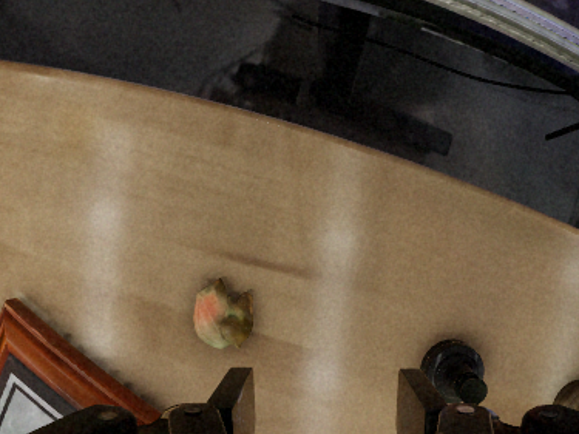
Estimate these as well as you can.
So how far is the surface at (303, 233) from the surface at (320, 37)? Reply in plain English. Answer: The segment joining the surface at (303, 233) and the surface at (320, 37) has a length of 61.6 cm.
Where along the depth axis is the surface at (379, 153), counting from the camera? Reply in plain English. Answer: Measured from the camera, the surface at (379, 153) is 20.5 cm away.
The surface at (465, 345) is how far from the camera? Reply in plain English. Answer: The surface at (465, 345) lies at roughly 18.9 cm from the camera.
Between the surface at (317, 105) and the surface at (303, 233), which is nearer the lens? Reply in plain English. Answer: Comparing the surface at (303, 233) and the surface at (317, 105), the smaller distance from the camera belongs to the surface at (303, 233).
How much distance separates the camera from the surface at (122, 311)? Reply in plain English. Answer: The depth at the surface at (122, 311) is 20.7 cm.
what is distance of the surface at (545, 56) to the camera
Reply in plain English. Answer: Seen from the camera, the surface at (545, 56) lies at a depth of 32.6 cm.
